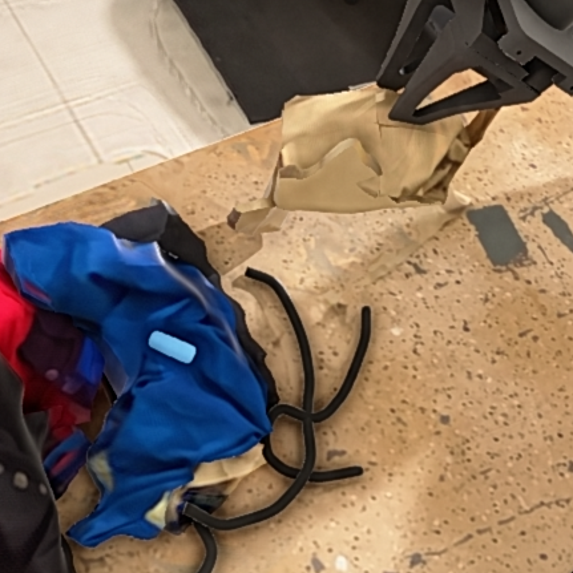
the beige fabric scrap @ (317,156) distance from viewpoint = 53.6 cm.
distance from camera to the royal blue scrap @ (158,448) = 49.9 cm.
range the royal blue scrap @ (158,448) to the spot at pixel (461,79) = 38.9 cm.
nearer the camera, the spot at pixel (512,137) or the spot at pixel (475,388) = The spot at pixel (475,388).
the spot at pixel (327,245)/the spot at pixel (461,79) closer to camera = The spot at pixel (327,245).
